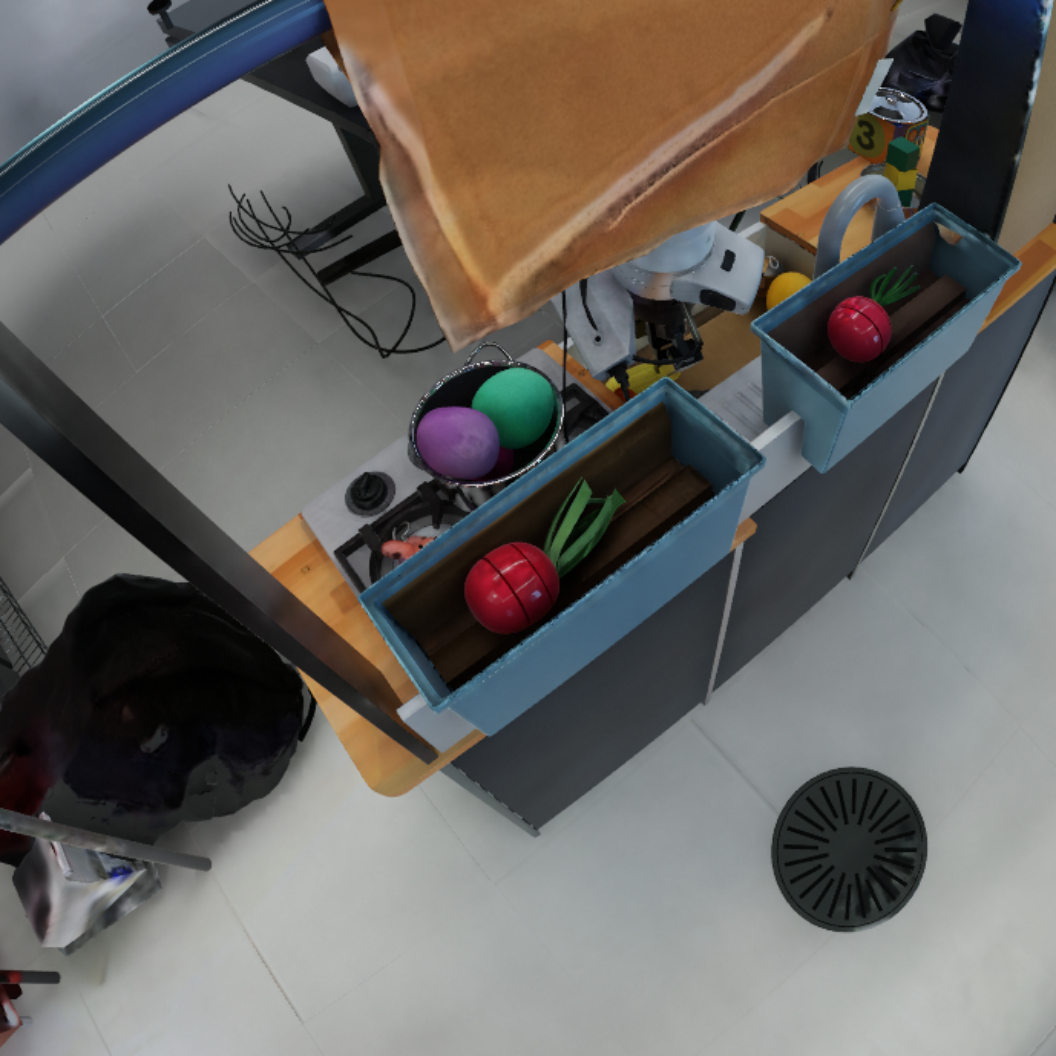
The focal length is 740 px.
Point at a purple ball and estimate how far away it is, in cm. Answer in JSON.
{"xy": [445, 429], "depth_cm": 55.2}
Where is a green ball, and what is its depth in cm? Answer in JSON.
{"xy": [501, 399], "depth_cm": 56.9}
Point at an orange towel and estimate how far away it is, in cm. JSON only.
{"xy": [624, 22], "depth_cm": 20.7}
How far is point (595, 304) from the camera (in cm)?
57.8
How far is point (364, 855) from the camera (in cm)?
115.9
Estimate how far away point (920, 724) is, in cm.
101.2
